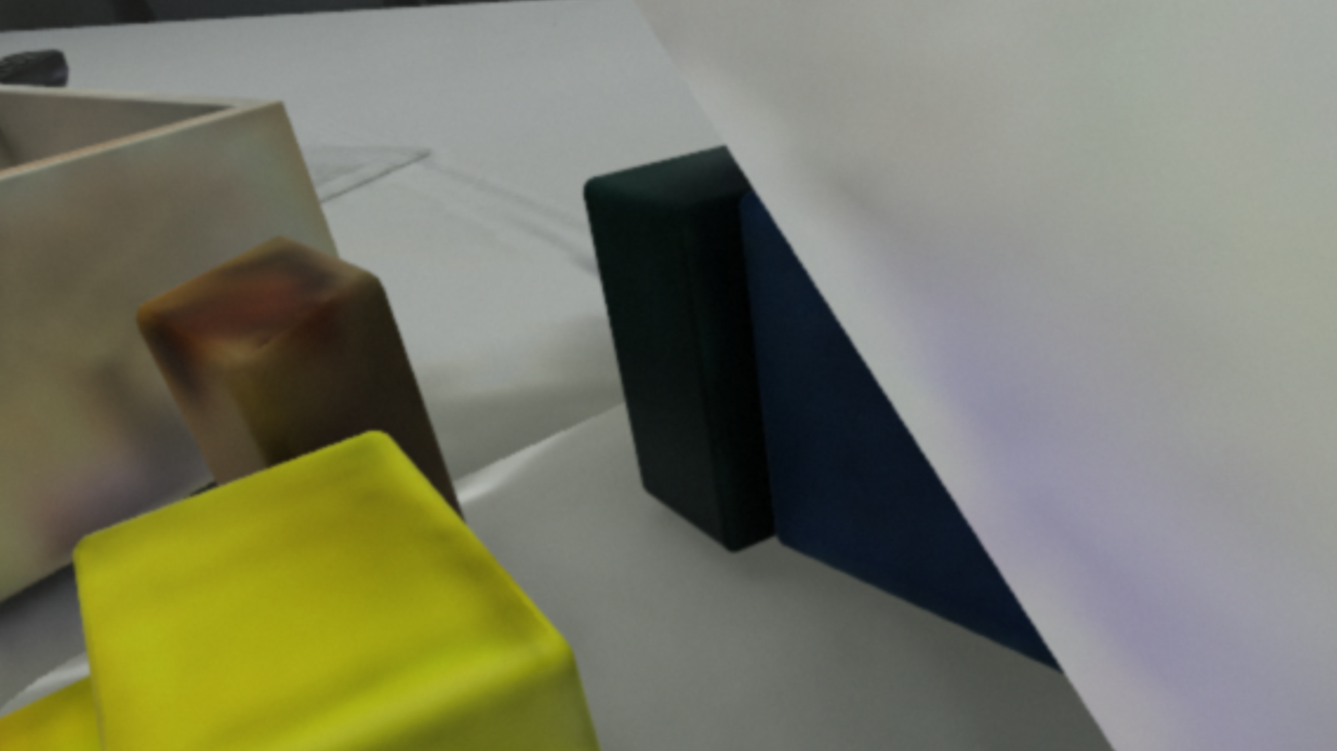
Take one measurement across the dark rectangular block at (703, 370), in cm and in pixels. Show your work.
Actual span ≈ 5.6 cm
Edge pixels: (661, 160), (739, 550)
Span in the image = √((739 − 661)² + (550 − 160)²) = 398 px
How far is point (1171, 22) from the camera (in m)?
0.044
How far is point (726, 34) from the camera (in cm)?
5.6
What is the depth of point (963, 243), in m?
0.045
